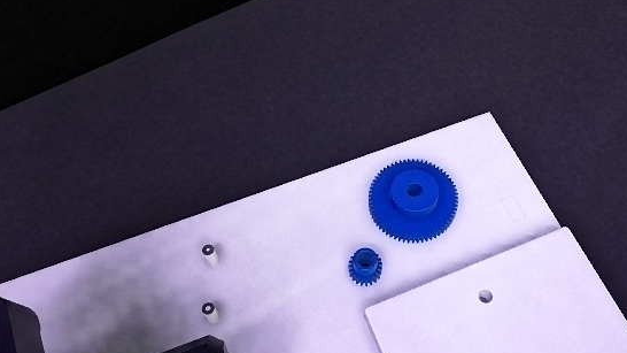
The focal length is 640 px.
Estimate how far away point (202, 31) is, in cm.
53.7
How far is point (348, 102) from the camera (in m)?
0.505
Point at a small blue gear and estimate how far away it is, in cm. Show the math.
Position in the image: (357, 259)
Edges: (365, 247), (365, 286)
Apparent span = 286 - 247 = 39 px
Physical span ≈ 2.7 cm
Depth = focal length * physical span / apparent span = 640 * 2.7 / 39 = 44.3 cm
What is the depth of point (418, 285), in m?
0.425
